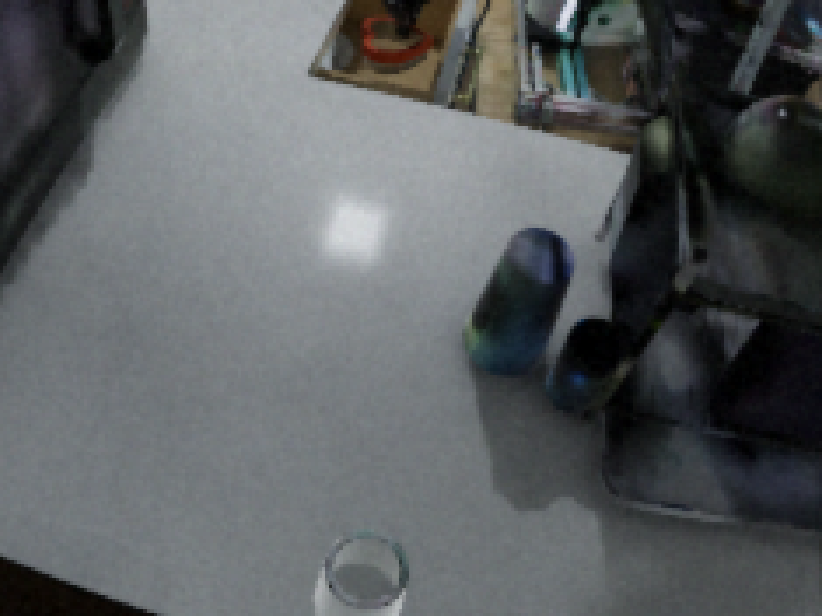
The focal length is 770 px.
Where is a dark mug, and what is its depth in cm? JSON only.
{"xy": [575, 365], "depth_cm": 63.2}
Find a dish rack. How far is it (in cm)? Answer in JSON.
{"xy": [669, 222], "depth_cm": 62.6}
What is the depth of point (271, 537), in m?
0.576
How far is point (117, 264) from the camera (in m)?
0.709
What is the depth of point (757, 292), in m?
0.491
